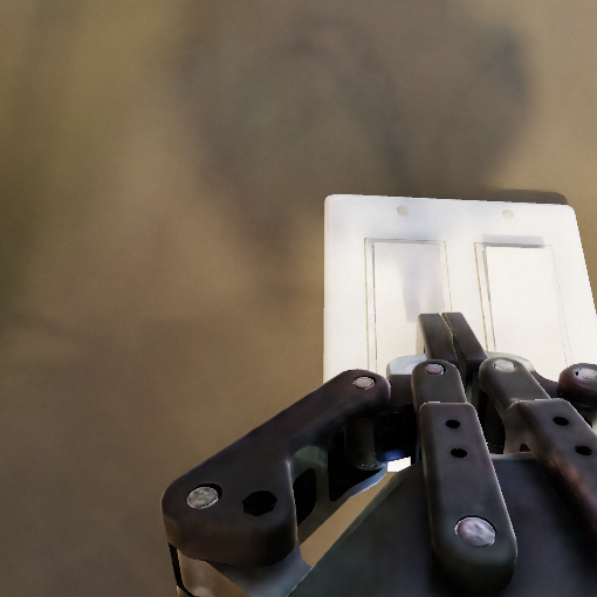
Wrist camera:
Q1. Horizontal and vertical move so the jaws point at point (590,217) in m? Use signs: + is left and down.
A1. [-0.079, -0.027]

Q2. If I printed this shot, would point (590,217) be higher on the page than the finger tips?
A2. yes

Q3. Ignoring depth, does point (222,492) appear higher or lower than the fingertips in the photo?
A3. lower

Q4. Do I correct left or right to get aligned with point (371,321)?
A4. left

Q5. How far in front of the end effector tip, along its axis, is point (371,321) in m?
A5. 0.020

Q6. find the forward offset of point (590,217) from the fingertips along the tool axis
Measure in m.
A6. 0.071

